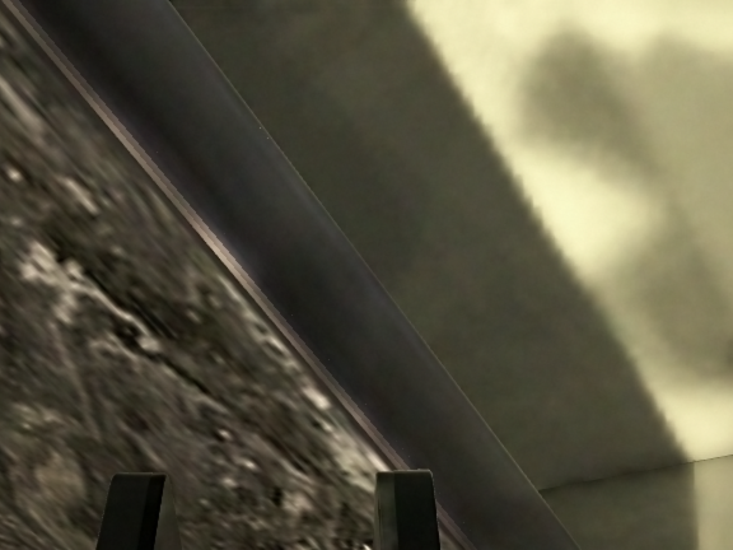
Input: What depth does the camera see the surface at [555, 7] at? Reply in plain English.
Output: The camera is separated from the surface at [555, 7] by 325 millimetres.
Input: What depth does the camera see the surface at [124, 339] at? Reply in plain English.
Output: The camera is separated from the surface at [124, 339] by 227 millimetres.
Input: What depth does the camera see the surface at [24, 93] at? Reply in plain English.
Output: The camera is separated from the surface at [24, 93] by 185 millimetres.
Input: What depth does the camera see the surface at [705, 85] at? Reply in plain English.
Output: The camera is separated from the surface at [705, 85] by 331 millimetres.
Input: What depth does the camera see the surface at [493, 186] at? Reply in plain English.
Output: The camera is separated from the surface at [493, 186] by 379 millimetres.
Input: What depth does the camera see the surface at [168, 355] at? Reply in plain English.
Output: The camera is separated from the surface at [168, 355] by 228 millimetres.
